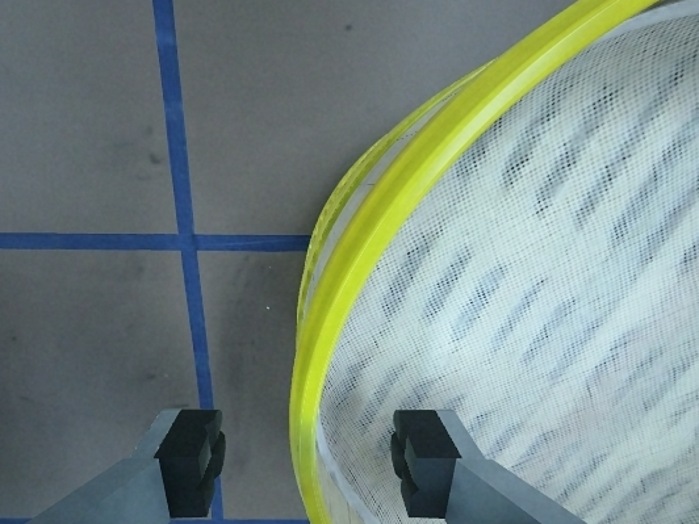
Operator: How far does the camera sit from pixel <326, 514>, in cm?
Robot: roughly 8.1cm
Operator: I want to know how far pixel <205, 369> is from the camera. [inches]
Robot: roughly 7.7in
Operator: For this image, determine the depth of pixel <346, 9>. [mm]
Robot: roughly 165mm
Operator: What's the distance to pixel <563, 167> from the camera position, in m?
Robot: roughly 0.106m
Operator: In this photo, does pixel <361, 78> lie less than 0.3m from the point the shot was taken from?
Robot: yes
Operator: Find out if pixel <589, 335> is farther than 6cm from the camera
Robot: yes
